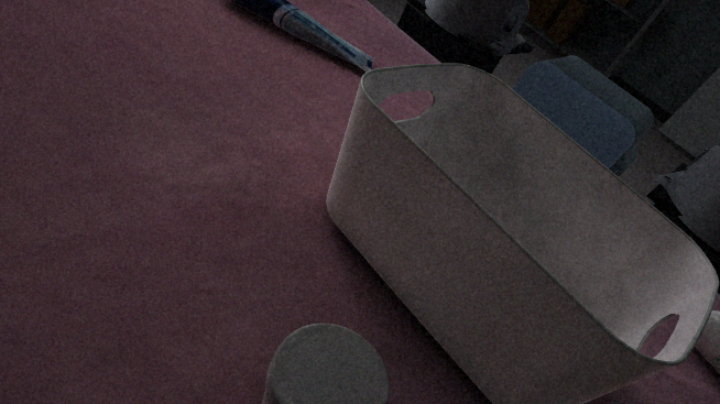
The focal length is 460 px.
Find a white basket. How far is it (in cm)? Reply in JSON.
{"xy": [526, 198], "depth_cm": 38.8}
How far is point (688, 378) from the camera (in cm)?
39.6
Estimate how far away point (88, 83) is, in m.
0.342
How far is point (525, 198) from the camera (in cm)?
38.8
